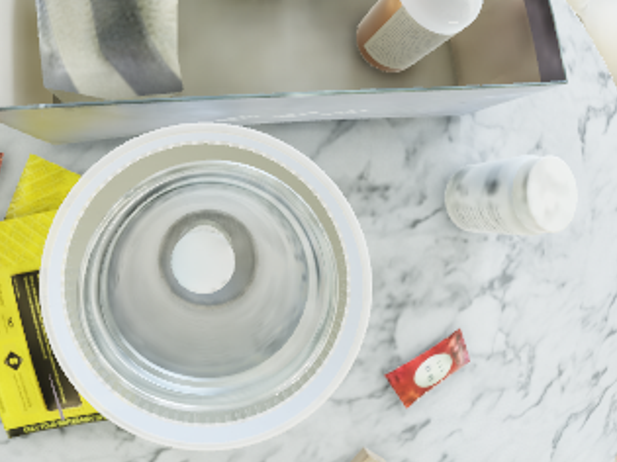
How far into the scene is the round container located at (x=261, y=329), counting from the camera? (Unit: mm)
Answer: 216 millimetres.
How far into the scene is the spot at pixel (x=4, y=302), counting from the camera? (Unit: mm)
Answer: 242 millimetres.
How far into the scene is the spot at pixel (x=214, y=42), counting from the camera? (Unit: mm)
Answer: 284 millimetres.
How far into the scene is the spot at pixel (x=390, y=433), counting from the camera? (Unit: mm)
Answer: 329 millimetres.
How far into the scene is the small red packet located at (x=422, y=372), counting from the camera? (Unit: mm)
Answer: 323 millimetres.
